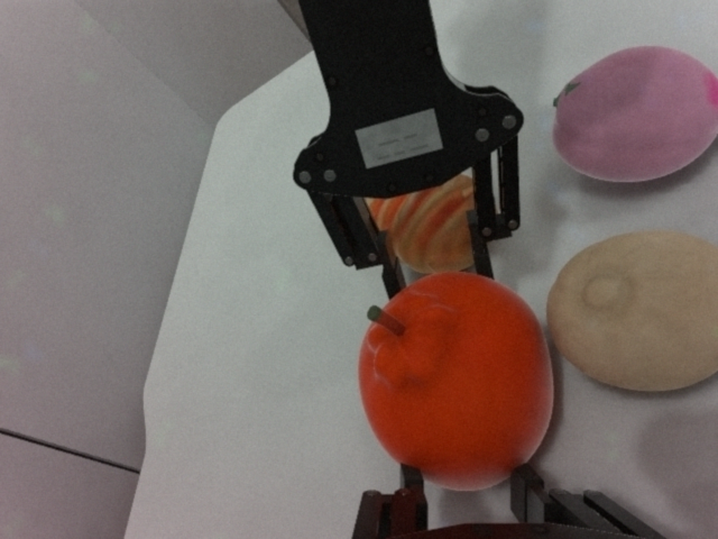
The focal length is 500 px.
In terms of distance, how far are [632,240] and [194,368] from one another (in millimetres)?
306

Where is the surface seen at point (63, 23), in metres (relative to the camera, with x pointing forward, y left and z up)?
(0.476, 0.279, 0.232)

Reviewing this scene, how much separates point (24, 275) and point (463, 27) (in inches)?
15.07

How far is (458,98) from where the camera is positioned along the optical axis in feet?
0.594

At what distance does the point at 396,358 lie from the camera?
17.4cm

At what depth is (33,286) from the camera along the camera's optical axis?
36.1 centimetres

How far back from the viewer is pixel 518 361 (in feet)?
0.579

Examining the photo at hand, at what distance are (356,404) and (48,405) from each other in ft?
0.723

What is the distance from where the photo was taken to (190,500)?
0.307 meters

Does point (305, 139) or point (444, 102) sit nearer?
point (444, 102)

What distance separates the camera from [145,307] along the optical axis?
17.19 inches

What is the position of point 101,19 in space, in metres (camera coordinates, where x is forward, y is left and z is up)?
(0.520, 0.265, 0.257)

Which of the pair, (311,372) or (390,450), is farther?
(311,372)

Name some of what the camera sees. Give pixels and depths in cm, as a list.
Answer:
- orange (460, 378): 17.2 cm
- pink fruit (616, 119): 20.9 cm

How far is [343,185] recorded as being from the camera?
20.2 centimetres

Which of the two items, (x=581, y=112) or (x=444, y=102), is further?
(x=581, y=112)

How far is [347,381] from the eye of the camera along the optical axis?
28.4cm

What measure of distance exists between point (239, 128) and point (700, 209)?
470 mm
